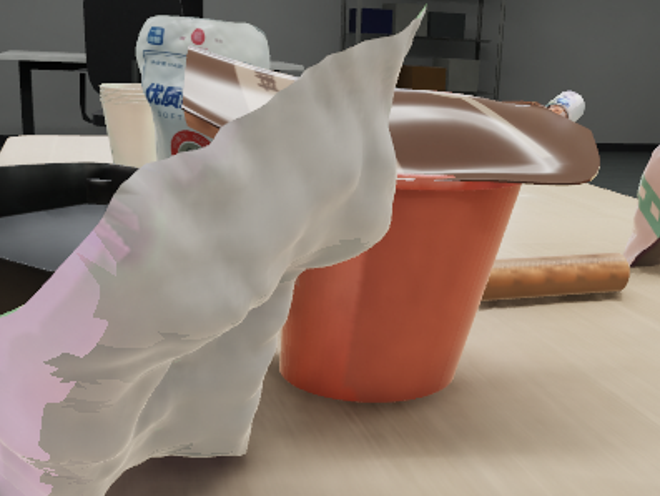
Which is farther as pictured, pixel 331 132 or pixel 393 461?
pixel 393 461

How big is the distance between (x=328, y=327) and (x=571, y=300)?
0.241m

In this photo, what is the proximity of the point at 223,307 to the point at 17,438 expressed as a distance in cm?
7.0

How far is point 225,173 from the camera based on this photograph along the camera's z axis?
19.9cm

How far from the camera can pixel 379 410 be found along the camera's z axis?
391 millimetres

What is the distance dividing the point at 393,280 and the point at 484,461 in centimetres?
8.5

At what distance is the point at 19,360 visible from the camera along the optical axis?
0.212 meters

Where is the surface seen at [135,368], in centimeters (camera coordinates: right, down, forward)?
(-4.6, 2.9, 21.2)

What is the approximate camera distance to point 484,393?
0.412m

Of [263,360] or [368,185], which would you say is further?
[263,360]

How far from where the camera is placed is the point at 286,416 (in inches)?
15.03

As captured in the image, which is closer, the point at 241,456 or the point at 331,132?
the point at 331,132

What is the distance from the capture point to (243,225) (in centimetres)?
20.5

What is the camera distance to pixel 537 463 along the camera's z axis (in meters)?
0.343

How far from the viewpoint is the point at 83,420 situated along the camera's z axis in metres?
0.228

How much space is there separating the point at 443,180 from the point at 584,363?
6.38 inches

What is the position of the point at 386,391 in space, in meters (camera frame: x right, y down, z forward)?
(0.026, 0.065, 0.396)

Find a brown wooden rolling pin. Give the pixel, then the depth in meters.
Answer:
[610, 273], 0.574 meters
